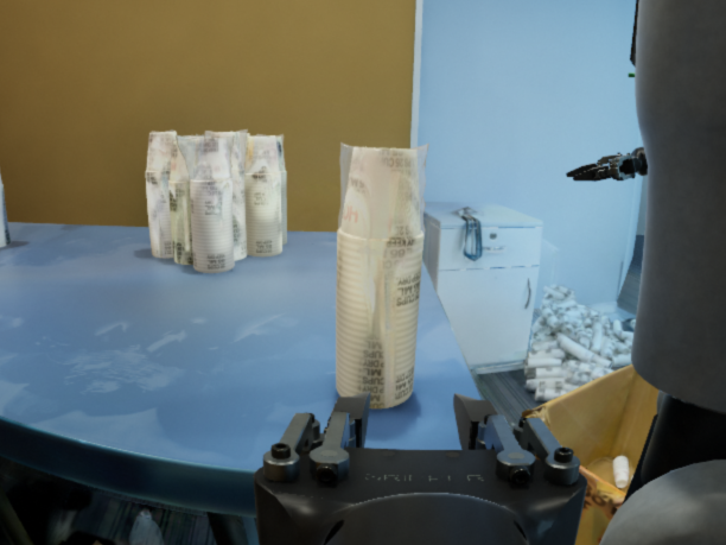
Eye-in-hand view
Does the surface at (337,392) sit on the left-hand side of the gripper in this picture? (yes/no)
yes
Do we move right or left to line up with the surface at (313,280)?
left
left or right of the gripper, the surface at (313,316)?
left
If the end effector travels 50 cm straight along where it's pointed, does it stop short of the surface at (313,280)? (yes/no)
no
